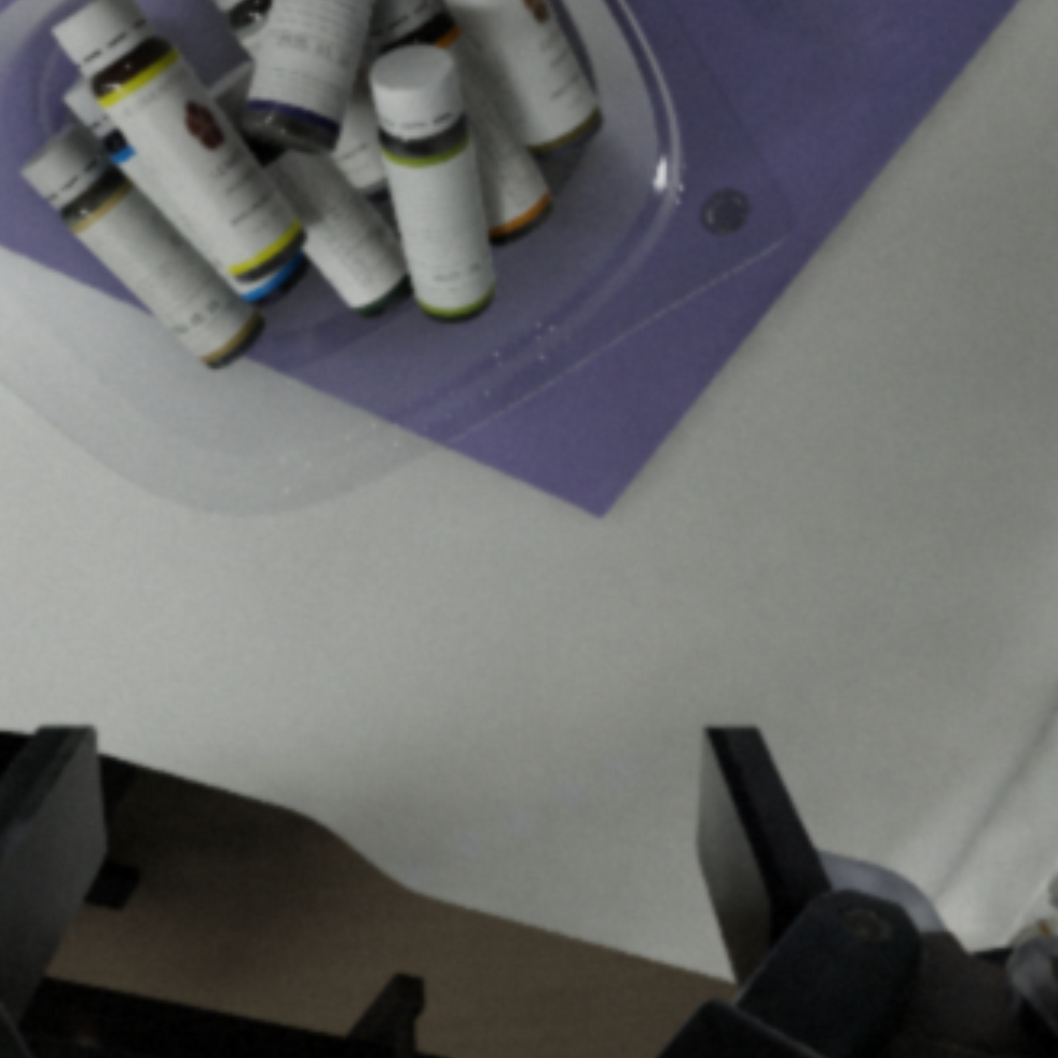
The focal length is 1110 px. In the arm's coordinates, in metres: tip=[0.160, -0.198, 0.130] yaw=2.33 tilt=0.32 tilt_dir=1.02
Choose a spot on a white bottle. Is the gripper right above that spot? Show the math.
White bottle: pixel (441, 276)
Going straight down, the gripper lands at: (389, 255)
Offset right in the picture: about 0.014 m
Offset up in the picture: about 0.002 m
Picture right, in the arm's axes = (cos(yaw), sin(yaw)) = (cos(2.33), sin(2.33)) = (-0.688, 0.725)
Picture up, in the arm's axes = (-sin(yaw), cos(yaw)) = (-0.725, -0.688)
Move = offset right * picture right + offset up * picture up = 0.014 * (-0.688, 0.725) + 0.002 * (-0.725, -0.688) = (-0.011, 0.009) m
Goal = tip + move = (0.160, -0.198) + (-0.011, 0.009) = (0.149, -0.189) m
Length of the move = sqrt((-0.011)^2 + 0.009^2) = 0.014 m
Lined up (within 0.02 m)? 0.014 < 0.02, so yes
